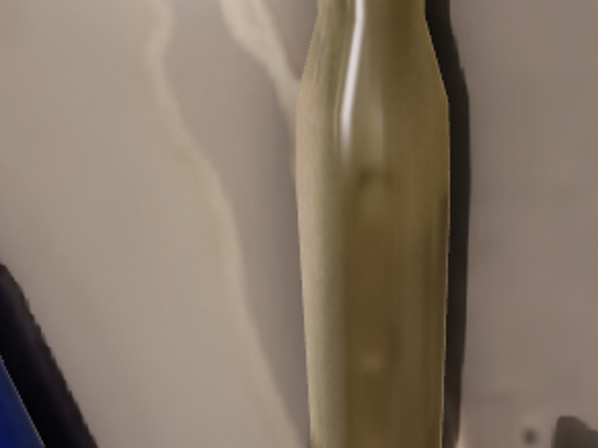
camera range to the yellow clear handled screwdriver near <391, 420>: 4.5 inches
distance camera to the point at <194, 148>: 4.9 inches
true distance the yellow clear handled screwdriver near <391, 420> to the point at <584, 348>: 1.1 inches
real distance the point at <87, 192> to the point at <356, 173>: 1.5 inches
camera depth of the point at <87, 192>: 5.0 inches
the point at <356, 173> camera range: 4.2 inches
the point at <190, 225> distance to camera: 5.0 inches
